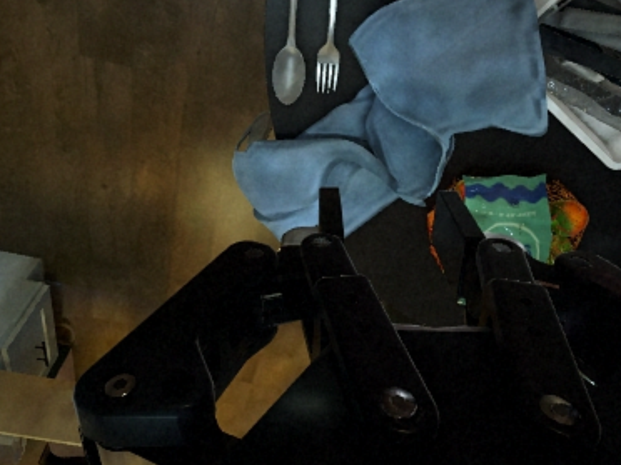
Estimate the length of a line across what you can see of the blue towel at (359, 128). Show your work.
Actual span ≈ 39.1 cm
Endpoints: (245, 197), (537, 22)
Span in pixels = √((537 − 245)² + (197 − 22)²) = 340 px
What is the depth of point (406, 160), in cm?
52.0
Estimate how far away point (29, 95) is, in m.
1.359
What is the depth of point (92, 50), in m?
1.270
